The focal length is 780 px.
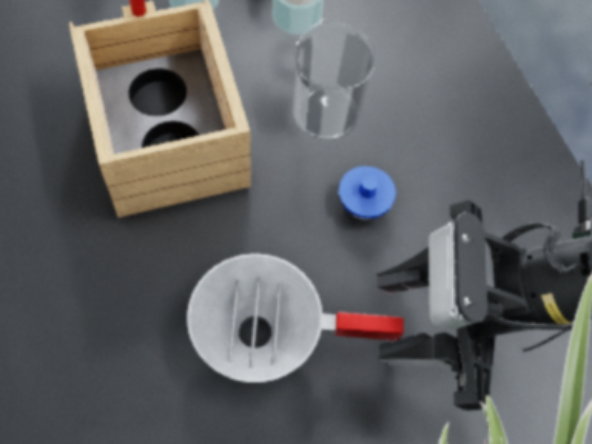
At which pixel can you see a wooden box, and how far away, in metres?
(159, 99), 0.793 metres

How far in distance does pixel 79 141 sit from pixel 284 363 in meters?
0.315

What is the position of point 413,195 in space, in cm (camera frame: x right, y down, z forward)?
(11.6, -2.6, 77.1)

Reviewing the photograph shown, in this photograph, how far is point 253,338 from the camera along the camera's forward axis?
66.1 cm

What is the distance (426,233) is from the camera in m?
0.754

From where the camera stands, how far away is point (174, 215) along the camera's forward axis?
2.458 ft

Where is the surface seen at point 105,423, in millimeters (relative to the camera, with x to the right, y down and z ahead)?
(-162, 172, 661)

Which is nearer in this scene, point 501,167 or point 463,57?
point 501,167

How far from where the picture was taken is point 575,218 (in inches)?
30.27

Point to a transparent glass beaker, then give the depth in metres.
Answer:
[319, 53], 0.766 metres

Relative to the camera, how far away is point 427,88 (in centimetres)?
82.8

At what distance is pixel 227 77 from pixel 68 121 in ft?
0.642

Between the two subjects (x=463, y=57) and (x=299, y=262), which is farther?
(x=463, y=57)

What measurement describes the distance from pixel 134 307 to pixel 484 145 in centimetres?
38.4

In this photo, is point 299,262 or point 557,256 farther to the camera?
point 299,262

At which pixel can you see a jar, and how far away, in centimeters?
[307, 6], 81.1 centimeters

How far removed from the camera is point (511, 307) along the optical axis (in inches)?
21.45

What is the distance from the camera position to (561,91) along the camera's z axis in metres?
1.234

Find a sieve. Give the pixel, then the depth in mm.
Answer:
(247, 298), 693 mm

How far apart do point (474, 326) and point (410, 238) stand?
0.618 ft

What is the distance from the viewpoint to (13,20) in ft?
2.757
